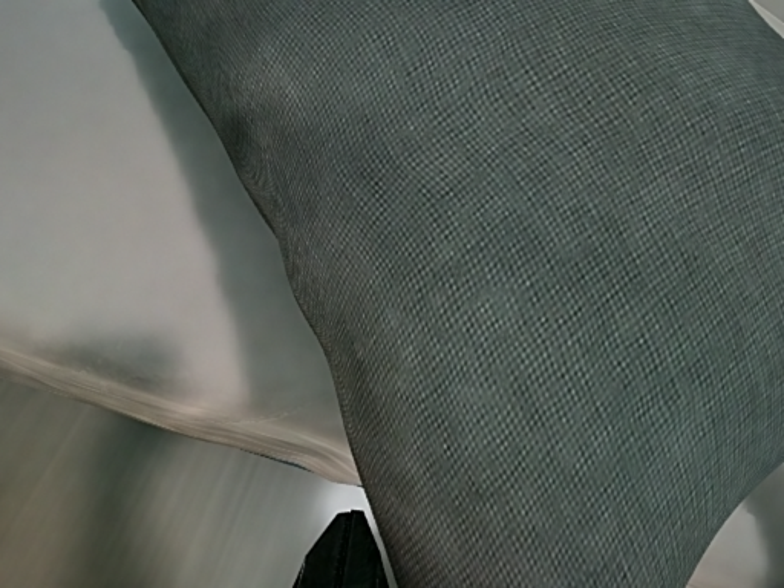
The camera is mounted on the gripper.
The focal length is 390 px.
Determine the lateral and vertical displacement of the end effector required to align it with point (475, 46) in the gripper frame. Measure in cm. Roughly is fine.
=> Right: 3 centimeters; up: 12 centimeters.
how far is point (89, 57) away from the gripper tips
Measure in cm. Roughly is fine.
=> 34 centimeters.
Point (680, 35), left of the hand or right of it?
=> Right.
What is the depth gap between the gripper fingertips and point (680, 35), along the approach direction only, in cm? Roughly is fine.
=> 4 centimeters.
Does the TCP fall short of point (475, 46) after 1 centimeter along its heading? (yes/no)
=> Yes.
